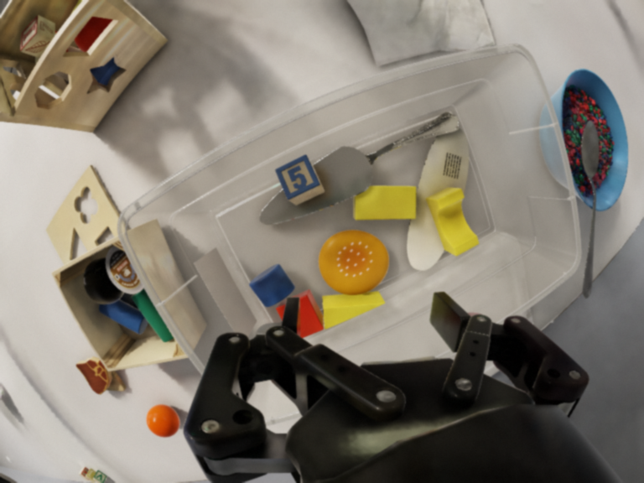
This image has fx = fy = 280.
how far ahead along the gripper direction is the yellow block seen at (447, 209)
8.8 cm
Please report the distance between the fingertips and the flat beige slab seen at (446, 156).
18.2 cm
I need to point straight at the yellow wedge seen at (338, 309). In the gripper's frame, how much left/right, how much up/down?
left 0.9 cm, then down 4.5 cm
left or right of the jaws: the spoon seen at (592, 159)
right
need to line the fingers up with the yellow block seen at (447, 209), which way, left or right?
right
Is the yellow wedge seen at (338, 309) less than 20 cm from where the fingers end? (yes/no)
yes
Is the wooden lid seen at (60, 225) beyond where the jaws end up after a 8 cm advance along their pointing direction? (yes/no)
yes
